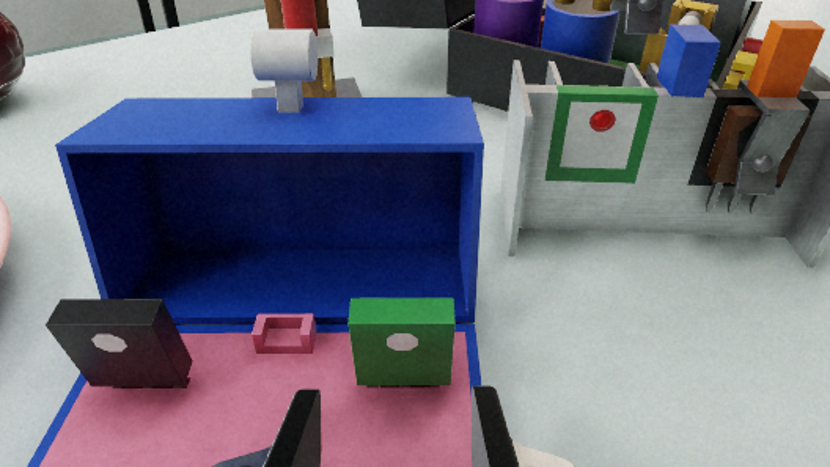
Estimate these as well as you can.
The span of the green block near (412, 359) from edge to edge is 0.03 m.
